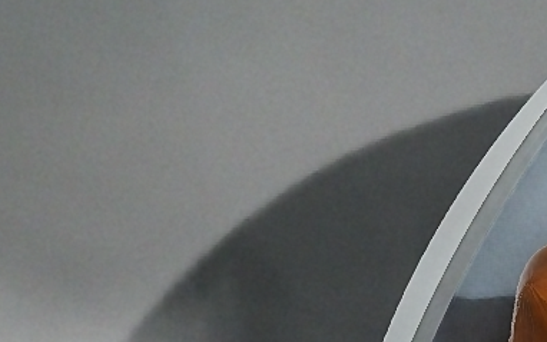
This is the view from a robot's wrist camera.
Which is further off, the point at (x=533, y=235) or the point at (x=531, y=331)?
=> the point at (x=533, y=235)
Estimate how far the point at (x=531, y=331) lies from the point at (x=434, y=325) in the physical scene.
=> 0.009 meters
Depth to the point at (x=437, y=249), please.
=> 0.112 meters
Which is closest to the camera between the point at (x=499, y=242) and the point at (x=434, y=325)?
=> the point at (x=434, y=325)
In this picture, how far from the camera is the point at (x=534, y=336)?
=> 0.100 meters
How far does the point at (x=517, y=318) lie from the point of view of this shot?
=> 0.102 meters
